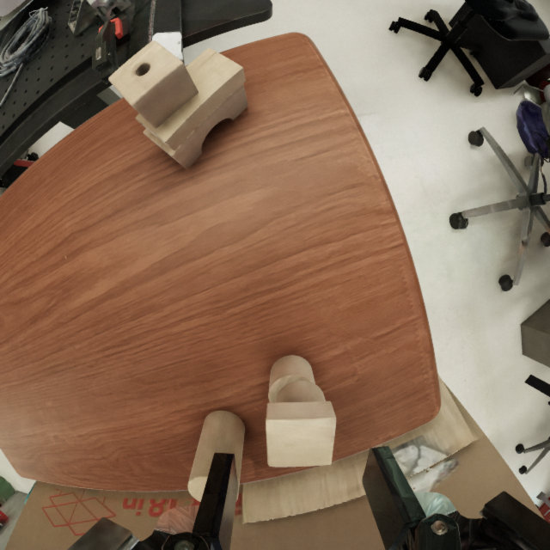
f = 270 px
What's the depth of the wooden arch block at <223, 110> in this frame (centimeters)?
14.1

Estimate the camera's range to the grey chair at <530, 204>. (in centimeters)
70.6

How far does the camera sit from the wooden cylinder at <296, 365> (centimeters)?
15.9

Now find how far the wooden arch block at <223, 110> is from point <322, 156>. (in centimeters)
7.0

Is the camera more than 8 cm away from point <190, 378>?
Yes

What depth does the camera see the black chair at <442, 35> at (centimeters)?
70.6

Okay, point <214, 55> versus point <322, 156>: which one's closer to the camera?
point <214, 55>

